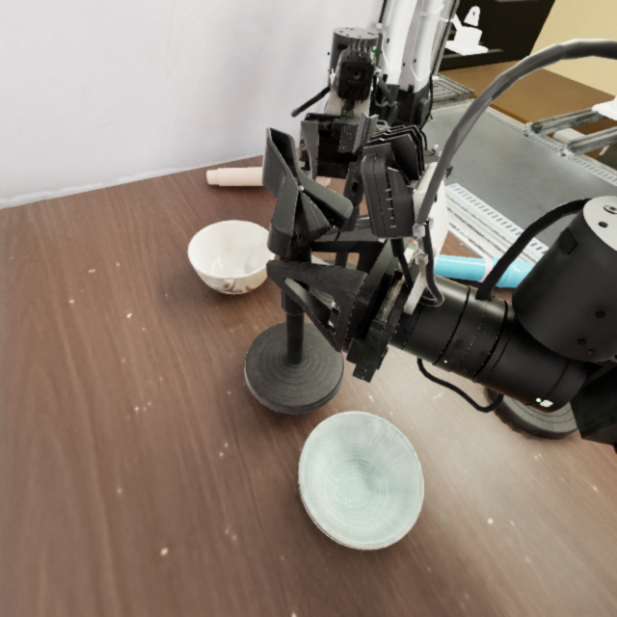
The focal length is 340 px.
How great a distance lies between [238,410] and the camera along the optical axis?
1.254ft

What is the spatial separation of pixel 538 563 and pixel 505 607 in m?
0.052

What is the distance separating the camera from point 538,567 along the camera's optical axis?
30.8 cm

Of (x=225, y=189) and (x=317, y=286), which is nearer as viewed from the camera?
(x=317, y=286)

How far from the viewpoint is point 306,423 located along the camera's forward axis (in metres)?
0.378

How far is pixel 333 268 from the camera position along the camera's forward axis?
0.716ft

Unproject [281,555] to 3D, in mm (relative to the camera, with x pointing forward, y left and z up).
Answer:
(302, 24, -220)

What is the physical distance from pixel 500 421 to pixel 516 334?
0.253 meters

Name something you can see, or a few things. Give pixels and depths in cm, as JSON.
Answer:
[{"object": "beige microphone", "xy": [223, 179], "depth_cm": 63.9}, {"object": "light green bowl", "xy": [383, 502], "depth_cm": 31.5}]

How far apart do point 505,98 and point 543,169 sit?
21.57 inches

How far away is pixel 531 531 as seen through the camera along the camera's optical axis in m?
0.326

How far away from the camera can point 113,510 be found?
12.41 inches

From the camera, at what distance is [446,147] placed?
146 mm

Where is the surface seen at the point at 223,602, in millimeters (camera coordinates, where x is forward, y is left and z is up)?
(280, 71, -243)

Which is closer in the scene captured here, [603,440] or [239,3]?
[603,440]

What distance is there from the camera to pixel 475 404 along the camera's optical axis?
0.814 ft

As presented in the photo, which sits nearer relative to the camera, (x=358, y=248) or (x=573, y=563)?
(x=358, y=248)

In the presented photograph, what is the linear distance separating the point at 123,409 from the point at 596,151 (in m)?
1.759
